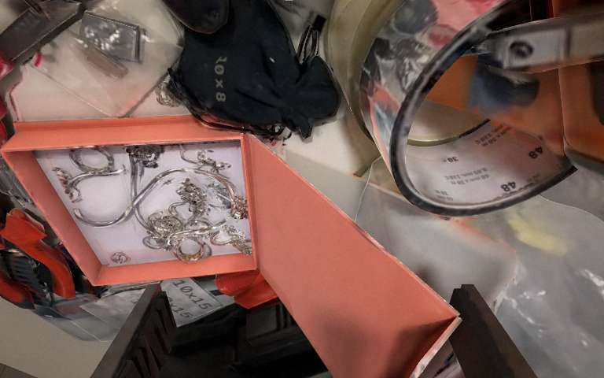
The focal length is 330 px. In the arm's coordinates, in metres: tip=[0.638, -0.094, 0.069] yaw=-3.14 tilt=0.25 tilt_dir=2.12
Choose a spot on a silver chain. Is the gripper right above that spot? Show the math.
Silver chain: pixel (184, 232)
Where the gripper would land: (291, 187)
Error right in the image ≈ -0.075 m
Error up in the image ≈ -0.076 m
Image right, in the arm's axes = (cos(yaw), sin(yaw)) = (cos(-3.14), sin(-3.14)) = (-1.000, -0.002)
Image up, in the arm's axes = (-sin(yaw), cos(yaw)) = (0.002, -1.000)
Move = error right × image right + error up × image up = -0.075 × (-1.000, -0.002) + (-0.076) × (0.002, -1.000) = (0.075, 0.076) m
Target = tip + move = (0.638, -0.094) + (0.075, 0.076) = (0.713, -0.018) m
Length of the move = √(0.075² + 0.076²) = 0.107 m
Lined up (within 0.02 m)? 0.107 ≥ 0.02, so no
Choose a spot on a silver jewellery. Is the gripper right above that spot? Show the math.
Silver jewellery: pixel (227, 206)
Where the gripper would land: (291, 187)
Error right in the image ≈ -0.041 m
Error up in the image ≈ -0.058 m
Image right, in the arm's axes = (cos(yaw), sin(yaw)) = (cos(-3.14), sin(-3.14)) = (-1.000, -0.002)
Image up, in the arm's axes = (-sin(yaw), cos(yaw)) = (0.002, -1.000)
Move = error right × image right + error up × image up = -0.041 × (-1.000, -0.002) + (-0.058) × (0.002, -1.000) = (0.041, 0.058) m
Target = tip + move = (0.638, -0.094) + (0.041, 0.058) = (0.679, -0.036) m
Length of the move = √(0.041² + 0.058²) = 0.071 m
Lined up (within 0.02 m)? 0.071 ≥ 0.02, so no
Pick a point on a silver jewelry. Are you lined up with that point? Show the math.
Silver jewelry: pixel (163, 227)
Where the gripper would land: (291, 187)
Error right in the image ≈ -0.089 m
Error up in the image ≈ -0.073 m
Image right, in the arm's axes = (cos(yaw), sin(yaw)) = (cos(-3.14), sin(-3.14)) = (-1.000, -0.002)
Image up, in the arm's axes = (-sin(yaw), cos(yaw)) = (0.002, -1.000)
Move = error right × image right + error up × image up = -0.089 × (-1.000, -0.002) + (-0.073) × (0.002, -1.000) = (0.089, 0.073) m
Target = tip + move = (0.638, -0.094) + (0.089, 0.073) = (0.727, -0.021) m
Length of the move = √(0.089² + 0.073²) = 0.115 m
Lined up (within 0.02 m)? 0.115 ≥ 0.02, so no
